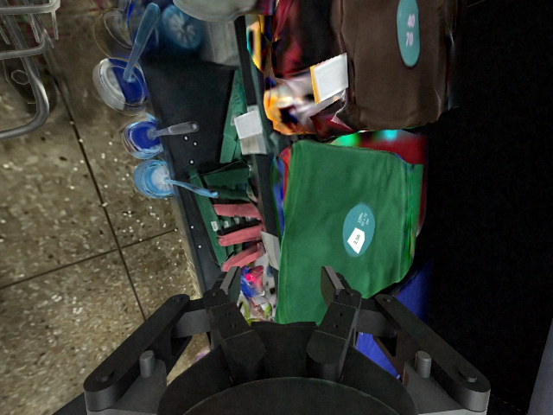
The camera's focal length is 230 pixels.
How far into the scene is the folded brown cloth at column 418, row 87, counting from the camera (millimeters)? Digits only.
299
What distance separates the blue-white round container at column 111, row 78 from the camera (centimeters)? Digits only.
55.3
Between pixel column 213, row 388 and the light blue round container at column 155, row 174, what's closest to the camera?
pixel column 213, row 388
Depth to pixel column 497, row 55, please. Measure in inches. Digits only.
16.5
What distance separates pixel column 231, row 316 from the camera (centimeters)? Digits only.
10.3
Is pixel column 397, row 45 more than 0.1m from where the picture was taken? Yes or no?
Yes.
